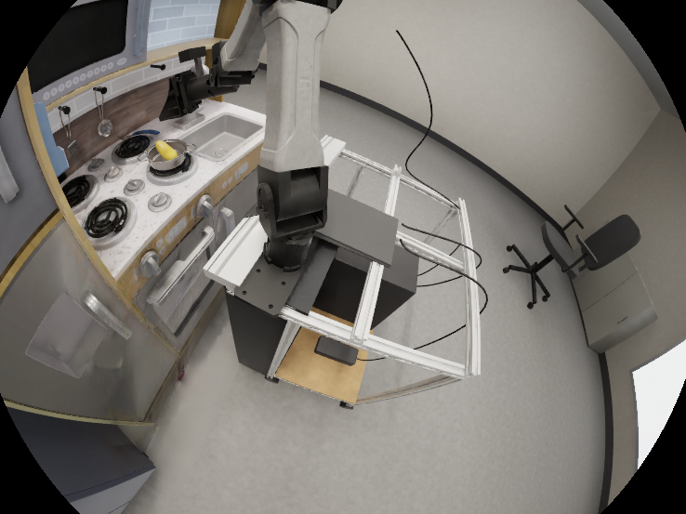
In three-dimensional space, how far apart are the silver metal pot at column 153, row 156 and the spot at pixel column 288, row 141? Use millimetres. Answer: 450 mm.
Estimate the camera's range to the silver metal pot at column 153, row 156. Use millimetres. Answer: 443 mm.
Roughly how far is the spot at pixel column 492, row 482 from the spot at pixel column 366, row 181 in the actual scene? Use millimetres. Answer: 2084 mm.
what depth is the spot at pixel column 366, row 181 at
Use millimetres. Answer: 1792 mm.
